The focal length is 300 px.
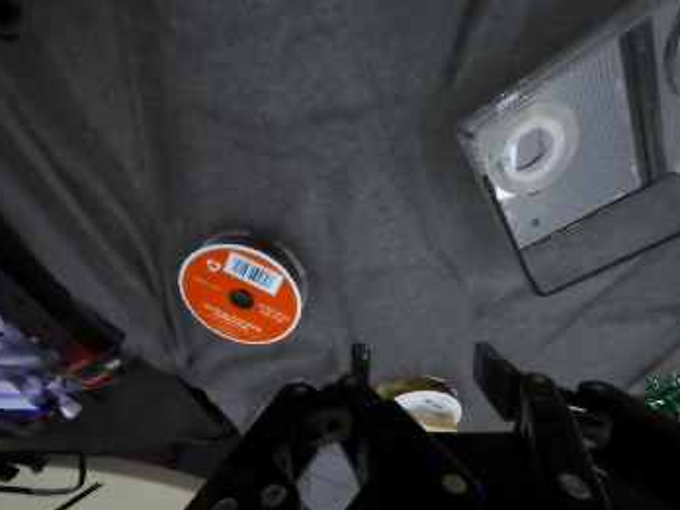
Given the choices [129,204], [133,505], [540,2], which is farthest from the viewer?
[133,505]

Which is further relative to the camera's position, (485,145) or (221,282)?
(221,282)

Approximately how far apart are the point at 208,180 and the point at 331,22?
0.129m

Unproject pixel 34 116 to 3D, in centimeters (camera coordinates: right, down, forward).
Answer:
(-18.7, -8.0, 22.1)

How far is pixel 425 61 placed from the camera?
7.59 inches

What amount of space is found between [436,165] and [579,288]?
0.181m

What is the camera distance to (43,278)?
289mm

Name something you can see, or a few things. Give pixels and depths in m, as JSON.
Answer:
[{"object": "clear tray", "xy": [665, 122], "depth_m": 0.178}, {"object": "small white roll", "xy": [555, 149], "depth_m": 0.188}, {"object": "orange ribbon spool", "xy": [212, 294], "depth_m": 0.254}]

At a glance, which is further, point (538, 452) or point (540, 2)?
point (540, 2)

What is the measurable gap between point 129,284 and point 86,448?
35.1cm

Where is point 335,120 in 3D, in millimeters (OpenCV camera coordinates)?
(0, -82, 211)

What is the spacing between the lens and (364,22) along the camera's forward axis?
7.46 inches

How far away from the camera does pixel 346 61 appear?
0.655 feet

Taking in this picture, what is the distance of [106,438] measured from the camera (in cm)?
40.8

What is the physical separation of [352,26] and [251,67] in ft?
0.211

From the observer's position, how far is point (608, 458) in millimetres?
88

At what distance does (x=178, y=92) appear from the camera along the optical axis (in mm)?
217

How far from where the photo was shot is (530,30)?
184 mm
